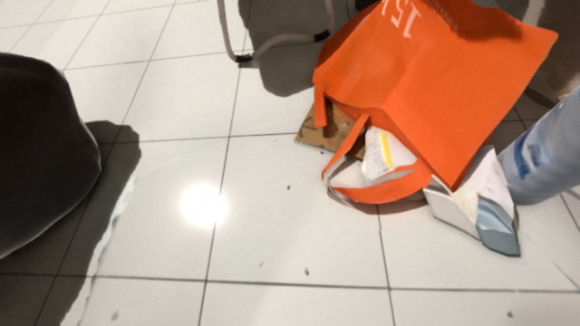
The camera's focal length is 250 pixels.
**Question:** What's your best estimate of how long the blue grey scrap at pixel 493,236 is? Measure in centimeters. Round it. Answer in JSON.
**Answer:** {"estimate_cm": 9}

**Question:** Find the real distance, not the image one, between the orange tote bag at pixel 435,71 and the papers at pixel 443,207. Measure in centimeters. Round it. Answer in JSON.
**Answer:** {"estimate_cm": 24}

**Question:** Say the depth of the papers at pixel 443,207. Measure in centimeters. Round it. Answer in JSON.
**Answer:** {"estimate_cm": 41}

